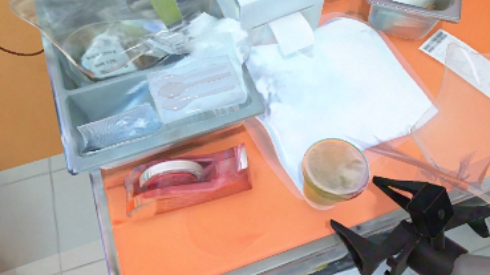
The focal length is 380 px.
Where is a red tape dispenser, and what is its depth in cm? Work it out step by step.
Pixel: (223, 183)
Edges: (126, 196), (248, 162)
Span in the image = sqrt((248 - 126)^2 + (196 - 162)^2) = 127 px
Real span ≈ 17.9 cm
Distance from the camera = focal length * real span / span in the image = 380 * 17.9 / 127 = 53.6 cm
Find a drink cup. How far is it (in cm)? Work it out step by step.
Pixel: (323, 182)
Edges: (302, 183), (364, 157)
Span in the image = sqrt((364 - 302)^2 + (183 - 157)^2) = 67 px
Real span ≈ 9.4 cm
Distance from the camera = focal length * real span / span in the image = 380 * 9.4 / 67 = 53.3 cm
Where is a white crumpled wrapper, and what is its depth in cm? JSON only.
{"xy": [237, 44], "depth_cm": 55.5}
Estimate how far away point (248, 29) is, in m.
0.638
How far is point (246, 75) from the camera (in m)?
0.581
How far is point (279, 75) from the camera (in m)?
0.641
